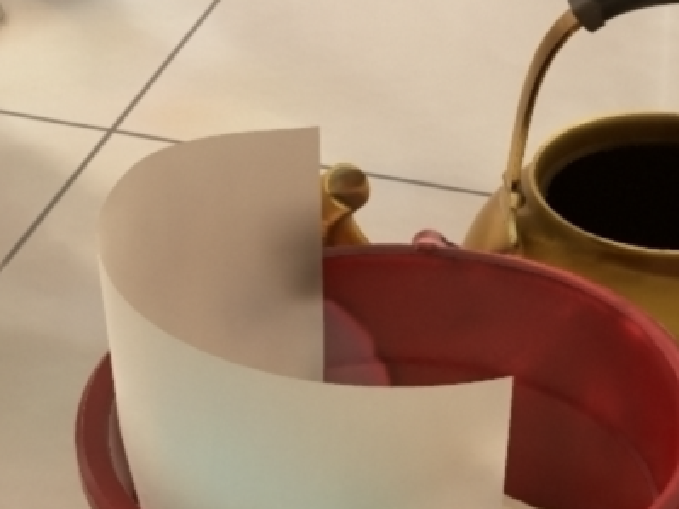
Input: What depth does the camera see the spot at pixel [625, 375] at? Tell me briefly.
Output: I'd say 993 millimetres.
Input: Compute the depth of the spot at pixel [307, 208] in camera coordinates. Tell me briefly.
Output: 969 millimetres, roughly.
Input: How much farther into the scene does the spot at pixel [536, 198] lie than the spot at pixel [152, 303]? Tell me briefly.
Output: 149 millimetres behind.
